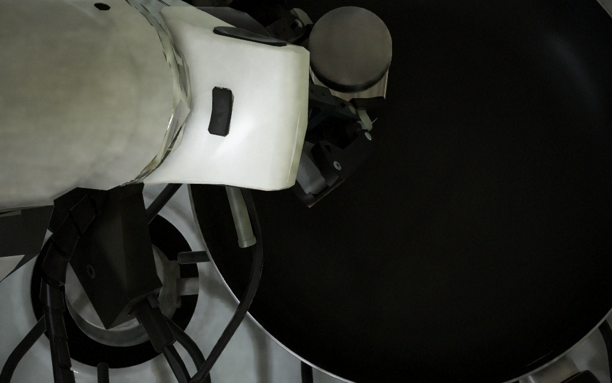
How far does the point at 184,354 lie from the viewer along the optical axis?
3.444 ft

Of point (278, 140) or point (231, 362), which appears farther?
point (231, 362)

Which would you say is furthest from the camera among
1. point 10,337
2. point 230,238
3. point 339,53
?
point 10,337

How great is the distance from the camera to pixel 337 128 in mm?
921

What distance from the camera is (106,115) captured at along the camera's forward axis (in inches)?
28.46

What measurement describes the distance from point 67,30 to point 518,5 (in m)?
0.382

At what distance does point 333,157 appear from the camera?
876 millimetres

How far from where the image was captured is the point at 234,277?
0.970m

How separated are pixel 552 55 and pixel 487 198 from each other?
9.3 centimetres

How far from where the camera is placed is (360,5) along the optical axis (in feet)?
3.351

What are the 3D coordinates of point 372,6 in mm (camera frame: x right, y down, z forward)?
(39, -108, 1022)

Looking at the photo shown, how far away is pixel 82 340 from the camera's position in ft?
3.642

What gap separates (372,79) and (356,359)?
16.5cm

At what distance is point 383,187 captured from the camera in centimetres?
100.8

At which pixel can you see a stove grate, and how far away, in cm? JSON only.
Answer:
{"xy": [20, 354], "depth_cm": 99.9}

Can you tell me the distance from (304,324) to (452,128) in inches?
5.65

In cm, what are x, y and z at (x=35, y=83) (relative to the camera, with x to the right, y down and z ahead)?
(-10.6, -4.2, 68.7)

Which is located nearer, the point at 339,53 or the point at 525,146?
the point at 339,53
